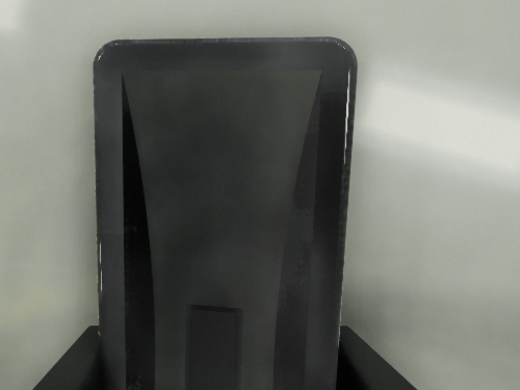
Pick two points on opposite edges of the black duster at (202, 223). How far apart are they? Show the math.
Physical size: about 4.7 cm
Endpoints: (95, 223), (347, 223)
Size in pixels = 347 - 95 = 252 px
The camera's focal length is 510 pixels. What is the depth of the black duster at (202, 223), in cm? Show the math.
Depth = focal length * physical size / size in pixels = 510 * 4.7 / 252 = 9.5 cm
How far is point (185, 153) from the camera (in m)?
0.095
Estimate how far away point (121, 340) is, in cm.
10.4
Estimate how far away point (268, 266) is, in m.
0.097
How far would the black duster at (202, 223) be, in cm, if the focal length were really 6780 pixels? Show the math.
Depth = focal length * physical size / size in pixels = 6780 * 4.7 / 252 = 126.5 cm
